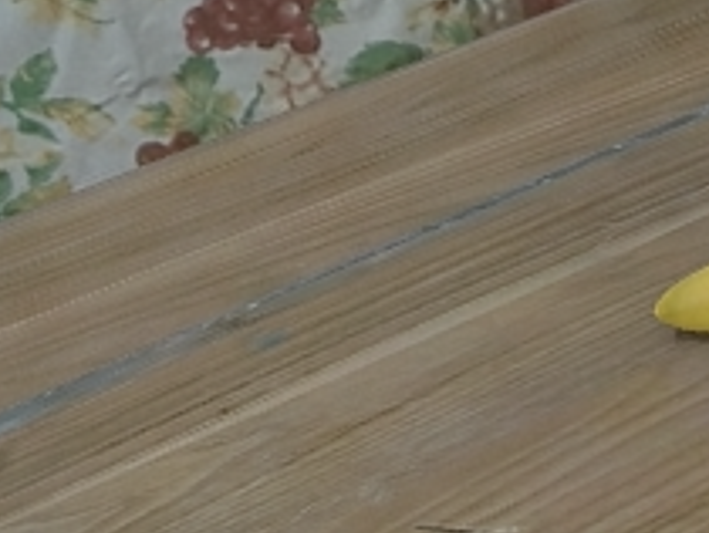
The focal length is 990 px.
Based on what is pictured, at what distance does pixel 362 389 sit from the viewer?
1.367 ft

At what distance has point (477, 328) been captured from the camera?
16.65 inches

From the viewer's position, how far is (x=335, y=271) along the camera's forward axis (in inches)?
20.05

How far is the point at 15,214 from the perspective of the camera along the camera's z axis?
74.0cm

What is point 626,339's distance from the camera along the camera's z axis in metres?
0.380

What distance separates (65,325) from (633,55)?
370 mm

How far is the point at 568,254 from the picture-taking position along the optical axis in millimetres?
446

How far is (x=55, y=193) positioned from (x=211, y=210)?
0.537 feet

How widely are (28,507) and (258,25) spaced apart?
395 millimetres

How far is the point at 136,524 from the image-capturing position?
1.304 feet

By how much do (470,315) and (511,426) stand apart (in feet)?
0.263

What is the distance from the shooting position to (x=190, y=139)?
74.5cm

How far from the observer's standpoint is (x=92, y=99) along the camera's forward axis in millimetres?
715

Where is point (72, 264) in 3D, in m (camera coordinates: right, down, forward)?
(-0.161, -0.001, 0.627)

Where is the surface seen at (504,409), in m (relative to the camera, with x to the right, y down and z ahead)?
(0.057, 0.055, 0.372)

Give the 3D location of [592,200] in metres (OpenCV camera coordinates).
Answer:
(0.118, -0.033, 0.479)
